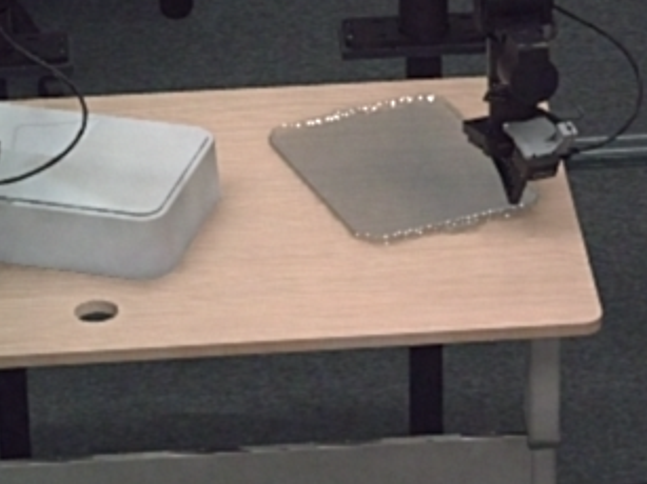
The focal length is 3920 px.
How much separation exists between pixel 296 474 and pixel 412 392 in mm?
570

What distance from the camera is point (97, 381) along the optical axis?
533.3 cm

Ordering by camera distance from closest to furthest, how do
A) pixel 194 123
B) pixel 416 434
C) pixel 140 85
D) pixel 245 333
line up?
1. pixel 245 333
2. pixel 194 123
3. pixel 416 434
4. pixel 140 85

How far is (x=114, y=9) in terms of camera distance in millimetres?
6329

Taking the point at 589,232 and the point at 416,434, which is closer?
the point at 416,434

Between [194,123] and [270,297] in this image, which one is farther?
[194,123]

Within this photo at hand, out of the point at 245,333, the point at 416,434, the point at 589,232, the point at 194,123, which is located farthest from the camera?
the point at 589,232

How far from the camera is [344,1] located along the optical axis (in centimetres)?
634.0

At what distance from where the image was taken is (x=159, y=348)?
167.31 inches

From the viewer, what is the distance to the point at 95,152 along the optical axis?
447.1 cm

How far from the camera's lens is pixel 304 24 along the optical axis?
20.569 ft

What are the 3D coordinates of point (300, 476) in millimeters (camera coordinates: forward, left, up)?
(4566, 27, -273)

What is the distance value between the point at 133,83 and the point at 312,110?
1.41 m

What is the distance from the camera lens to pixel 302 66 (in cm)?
614.1

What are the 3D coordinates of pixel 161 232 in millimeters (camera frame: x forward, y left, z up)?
(4355, 180, 11)

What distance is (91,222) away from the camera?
4357 mm

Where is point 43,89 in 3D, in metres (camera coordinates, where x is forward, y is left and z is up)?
(6.005, 0.429, 0.234)

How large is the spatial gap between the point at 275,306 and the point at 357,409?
0.96 metres

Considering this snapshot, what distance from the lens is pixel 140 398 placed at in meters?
5.29

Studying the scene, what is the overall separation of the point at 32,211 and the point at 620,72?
75.27 inches

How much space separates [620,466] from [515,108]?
0.85m

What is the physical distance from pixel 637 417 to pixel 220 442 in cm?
55.7
